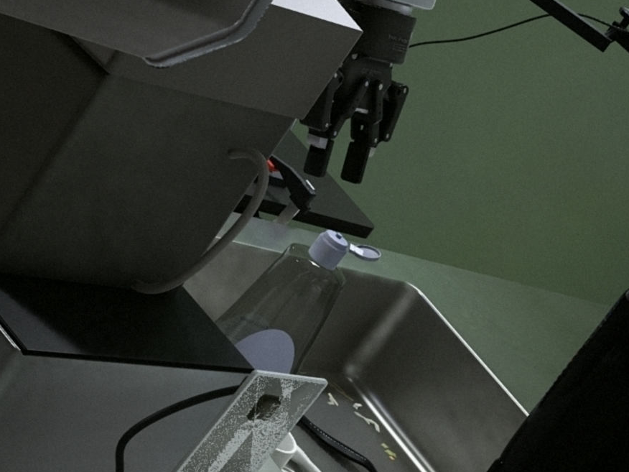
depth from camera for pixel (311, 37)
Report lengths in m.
1.84 m

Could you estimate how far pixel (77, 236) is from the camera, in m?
1.82 m

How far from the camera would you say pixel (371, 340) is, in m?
3.04 m

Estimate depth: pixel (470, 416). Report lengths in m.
2.92 m

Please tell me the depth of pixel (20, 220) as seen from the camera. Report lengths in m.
1.76 m

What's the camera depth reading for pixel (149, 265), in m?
1.91 m

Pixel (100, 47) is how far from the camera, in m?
1.71 m

